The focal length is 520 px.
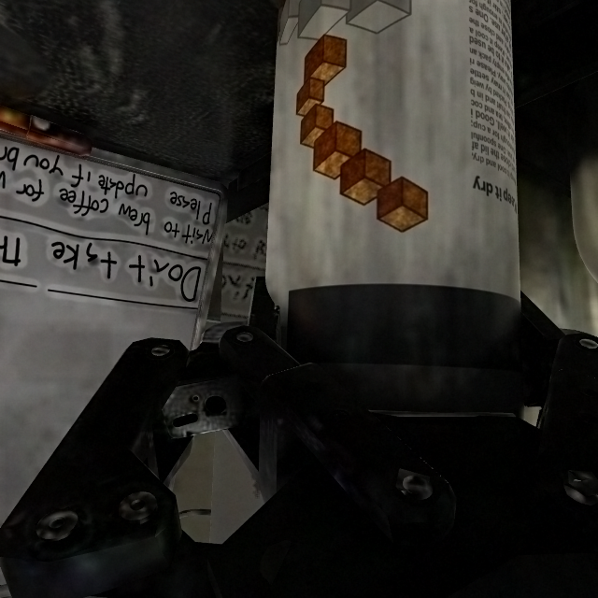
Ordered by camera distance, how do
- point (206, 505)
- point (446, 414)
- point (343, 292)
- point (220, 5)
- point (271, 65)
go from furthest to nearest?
point (206, 505) → point (271, 65) → point (220, 5) → point (343, 292) → point (446, 414)

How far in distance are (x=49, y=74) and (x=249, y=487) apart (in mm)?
283

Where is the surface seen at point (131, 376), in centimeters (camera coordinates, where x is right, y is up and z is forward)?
(-3.4, -1.6, 10.6)

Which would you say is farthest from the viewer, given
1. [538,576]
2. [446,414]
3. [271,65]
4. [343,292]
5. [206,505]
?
[206,505]

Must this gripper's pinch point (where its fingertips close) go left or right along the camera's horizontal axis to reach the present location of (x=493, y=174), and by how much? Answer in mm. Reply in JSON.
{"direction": "right", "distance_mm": 24}

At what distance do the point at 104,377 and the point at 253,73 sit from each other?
0.260 meters

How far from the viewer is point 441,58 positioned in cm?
13.5

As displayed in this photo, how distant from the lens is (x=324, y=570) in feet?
0.234

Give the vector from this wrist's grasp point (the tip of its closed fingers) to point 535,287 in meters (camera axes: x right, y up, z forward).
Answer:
(0.109, 0.006, 0.124)

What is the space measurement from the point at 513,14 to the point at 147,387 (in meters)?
0.235

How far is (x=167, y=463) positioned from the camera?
0.115m

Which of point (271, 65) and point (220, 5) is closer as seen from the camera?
point (220, 5)

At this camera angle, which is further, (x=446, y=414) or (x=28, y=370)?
(x=28, y=370)

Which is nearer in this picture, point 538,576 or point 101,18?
point 538,576

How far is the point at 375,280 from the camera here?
0.411 feet

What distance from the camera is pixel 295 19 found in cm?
15.4

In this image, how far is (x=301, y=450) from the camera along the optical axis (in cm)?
10.6

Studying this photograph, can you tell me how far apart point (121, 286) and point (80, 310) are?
0.036 m

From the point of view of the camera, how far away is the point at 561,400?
0.096 meters

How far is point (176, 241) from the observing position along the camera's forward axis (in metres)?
0.430

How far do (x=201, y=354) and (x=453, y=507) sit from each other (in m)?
0.070

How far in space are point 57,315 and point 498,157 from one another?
0.345 meters

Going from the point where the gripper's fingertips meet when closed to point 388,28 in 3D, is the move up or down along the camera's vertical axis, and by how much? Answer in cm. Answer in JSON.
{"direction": "up", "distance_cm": 7.0}

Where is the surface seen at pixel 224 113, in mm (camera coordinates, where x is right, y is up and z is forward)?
(-49, 121, 339)

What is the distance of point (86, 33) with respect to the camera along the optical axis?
267 mm

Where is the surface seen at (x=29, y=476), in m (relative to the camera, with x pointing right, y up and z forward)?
(-0.206, -0.135, 0.397)

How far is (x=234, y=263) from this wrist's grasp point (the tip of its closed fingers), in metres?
0.243
